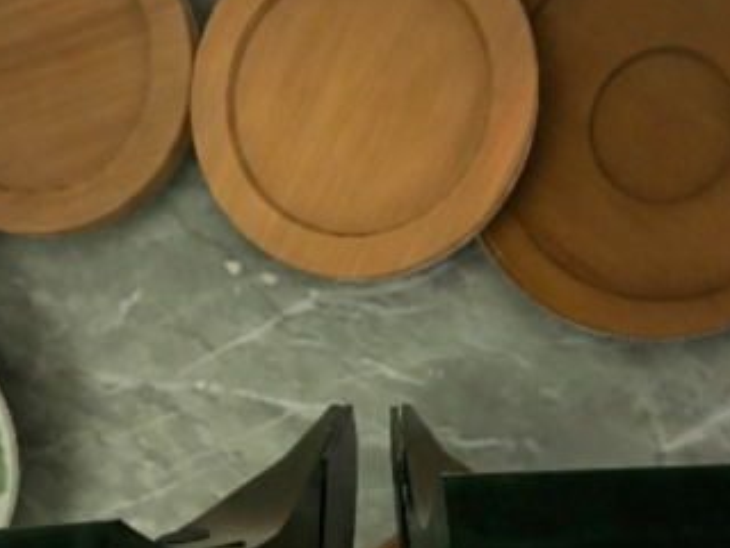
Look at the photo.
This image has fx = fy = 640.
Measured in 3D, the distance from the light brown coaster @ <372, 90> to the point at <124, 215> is 7.8 centimeters.
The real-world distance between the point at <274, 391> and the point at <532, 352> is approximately 7.6 centimeters.
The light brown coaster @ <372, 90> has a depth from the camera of 17.2 centimeters.
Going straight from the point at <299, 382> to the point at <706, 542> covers 16.0 centimeters.
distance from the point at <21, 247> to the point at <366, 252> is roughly 10.3 centimeters
